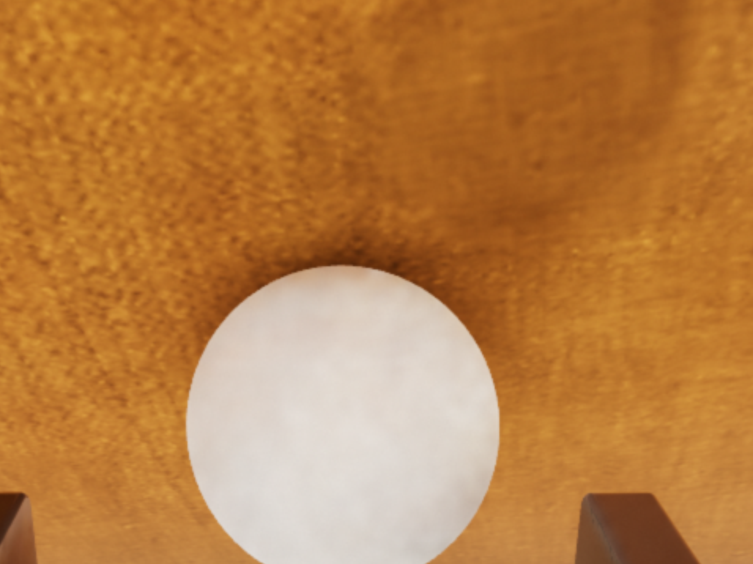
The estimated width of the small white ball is 3.4 centimetres.
